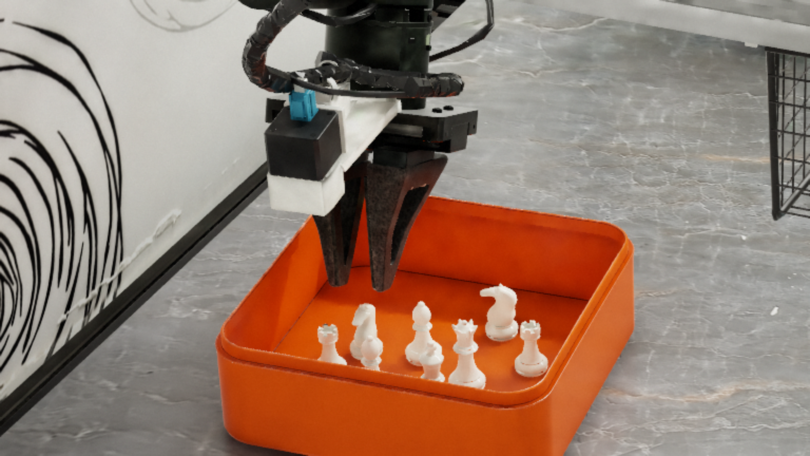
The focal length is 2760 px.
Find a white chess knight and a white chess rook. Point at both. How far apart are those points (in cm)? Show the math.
White chess knight: at (496, 315), depth ≈ 153.1 cm
White chess rook: at (523, 364), depth ≈ 150.2 cm
Difference across the image ≈ 3.0 cm
Depth difference = 153.1 − 150.2 = 2.9 cm
Total distance = √(difference across the image² + depth difference²) = √(3.0² + 2.9²) = 4.2 cm
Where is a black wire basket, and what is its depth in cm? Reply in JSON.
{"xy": [774, 64], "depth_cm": 101.0}
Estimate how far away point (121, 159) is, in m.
1.673
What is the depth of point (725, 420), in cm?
146.6
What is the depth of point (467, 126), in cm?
149.1
